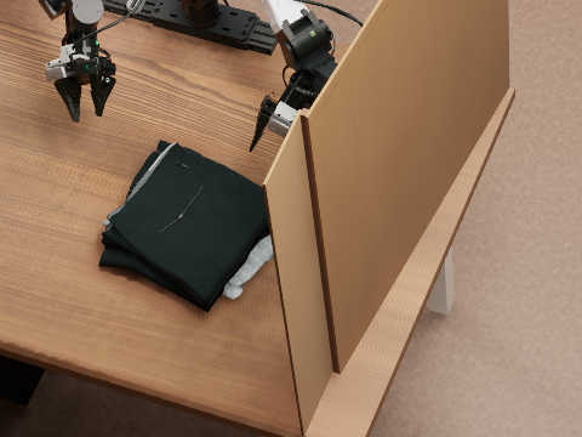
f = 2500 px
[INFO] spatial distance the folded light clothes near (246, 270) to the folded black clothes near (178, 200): 18 cm
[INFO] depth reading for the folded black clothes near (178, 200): 454 cm
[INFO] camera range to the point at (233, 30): 480 cm
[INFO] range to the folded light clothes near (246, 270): 450 cm
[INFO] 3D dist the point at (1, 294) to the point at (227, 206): 44 cm
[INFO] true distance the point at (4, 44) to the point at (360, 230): 102 cm
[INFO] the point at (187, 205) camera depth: 452 cm
